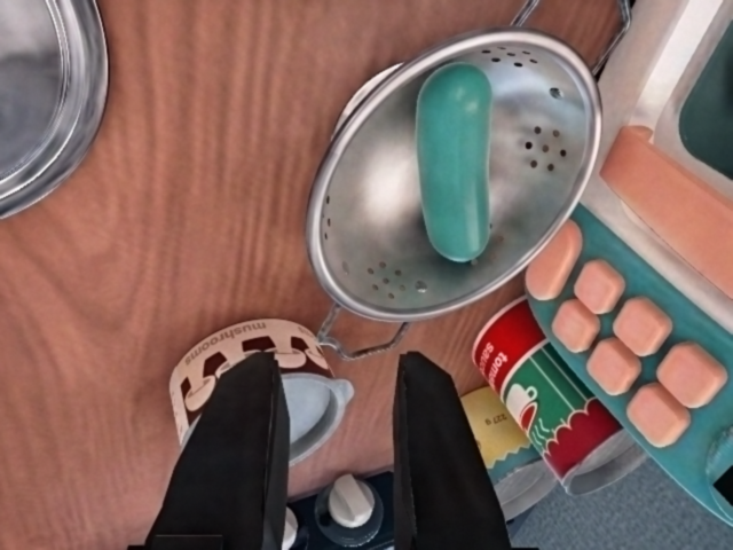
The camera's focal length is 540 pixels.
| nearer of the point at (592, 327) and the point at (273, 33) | The point at (273, 33) |
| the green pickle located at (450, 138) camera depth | 16 cm |
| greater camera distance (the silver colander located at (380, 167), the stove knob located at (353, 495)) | The stove knob |
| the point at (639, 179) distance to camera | 18 cm |
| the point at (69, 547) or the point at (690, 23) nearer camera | The point at (690, 23) |
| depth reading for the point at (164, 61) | 14 cm |
